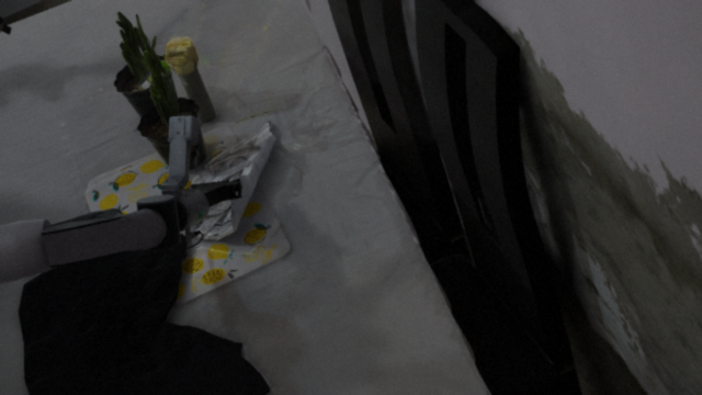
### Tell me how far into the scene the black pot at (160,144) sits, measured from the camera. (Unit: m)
2.64 meters.

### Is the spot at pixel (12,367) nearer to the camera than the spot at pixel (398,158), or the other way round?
That's the spot at pixel (12,367).

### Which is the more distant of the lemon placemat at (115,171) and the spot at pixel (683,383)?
I think the lemon placemat at (115,171).

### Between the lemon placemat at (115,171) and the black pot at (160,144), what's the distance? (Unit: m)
The distance is about 0.17 meters.

